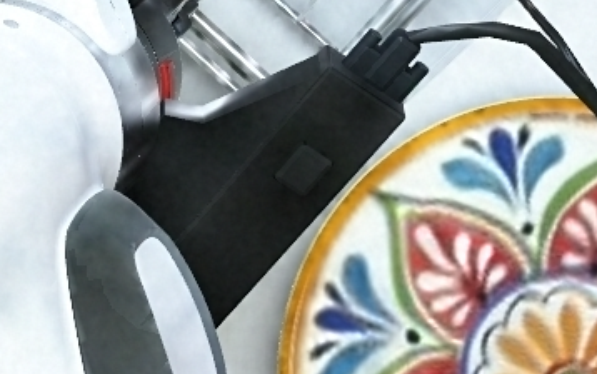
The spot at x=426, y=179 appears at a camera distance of one hundred twenty-five centimetres.
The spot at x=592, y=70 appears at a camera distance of one hundred twenty-nine centimetres.
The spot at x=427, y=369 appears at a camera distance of one hundred twenty-four centimetres.
